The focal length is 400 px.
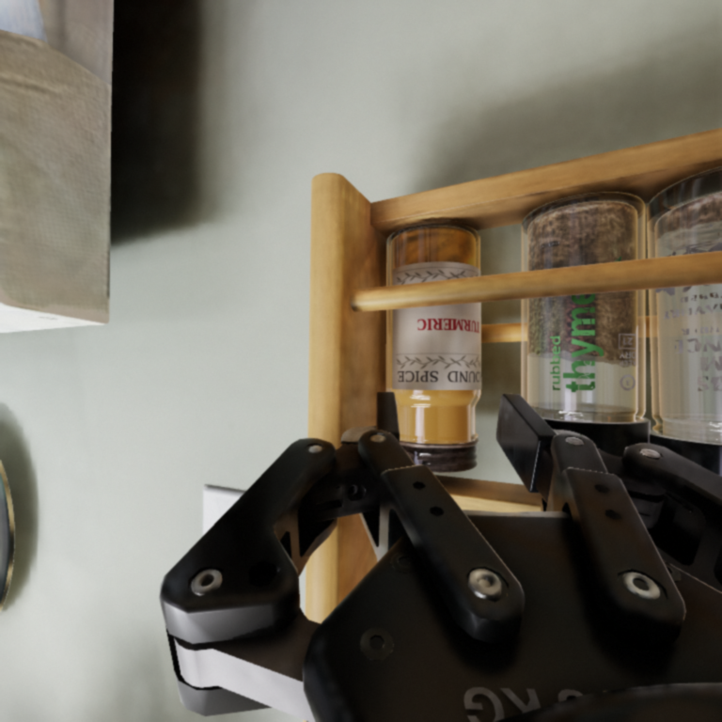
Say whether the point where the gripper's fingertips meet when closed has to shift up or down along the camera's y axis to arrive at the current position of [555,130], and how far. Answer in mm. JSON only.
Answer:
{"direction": "up", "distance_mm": 146}

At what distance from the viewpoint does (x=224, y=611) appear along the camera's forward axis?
2.59 inches

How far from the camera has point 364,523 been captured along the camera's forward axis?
119 millimetres

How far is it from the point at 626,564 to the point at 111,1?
392 mm

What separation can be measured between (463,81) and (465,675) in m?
0.282

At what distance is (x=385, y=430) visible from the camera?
129 mm

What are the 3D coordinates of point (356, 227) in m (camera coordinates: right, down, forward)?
(-0.002, -0.058, 0.173)

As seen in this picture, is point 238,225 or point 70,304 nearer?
point 70,304

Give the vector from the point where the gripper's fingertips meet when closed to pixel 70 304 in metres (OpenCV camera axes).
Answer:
(-0.207, -0.055, 0.068)

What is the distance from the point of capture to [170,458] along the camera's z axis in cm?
33.7

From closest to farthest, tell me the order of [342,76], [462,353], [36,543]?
1. [462,353]
2. [342,76]
3. [36,543]

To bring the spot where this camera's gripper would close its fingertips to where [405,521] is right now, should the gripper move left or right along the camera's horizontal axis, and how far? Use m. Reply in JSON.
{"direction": "left", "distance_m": 0.026}

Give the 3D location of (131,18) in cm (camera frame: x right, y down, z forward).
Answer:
(-22.3, -33.2, 38.3)

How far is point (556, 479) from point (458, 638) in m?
0.060

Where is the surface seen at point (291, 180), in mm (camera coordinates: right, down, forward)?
(-51, -132, 291)

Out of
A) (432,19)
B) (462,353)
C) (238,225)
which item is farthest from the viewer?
(238,225)

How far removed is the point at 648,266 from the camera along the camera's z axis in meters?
0.121

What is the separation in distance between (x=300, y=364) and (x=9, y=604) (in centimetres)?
46.7

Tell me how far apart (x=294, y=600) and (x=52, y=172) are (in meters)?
0.273

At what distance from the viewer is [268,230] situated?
0.299 meters

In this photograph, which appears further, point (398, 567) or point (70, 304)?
point (70, 304)

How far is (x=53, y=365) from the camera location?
420 mm

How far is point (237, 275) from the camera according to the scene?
1.020 feet

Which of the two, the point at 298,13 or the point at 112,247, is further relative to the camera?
the point at 112,247

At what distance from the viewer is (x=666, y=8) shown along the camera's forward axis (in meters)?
0.193

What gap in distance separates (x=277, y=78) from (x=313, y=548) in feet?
1.087

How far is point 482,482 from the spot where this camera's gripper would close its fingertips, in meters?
0.044
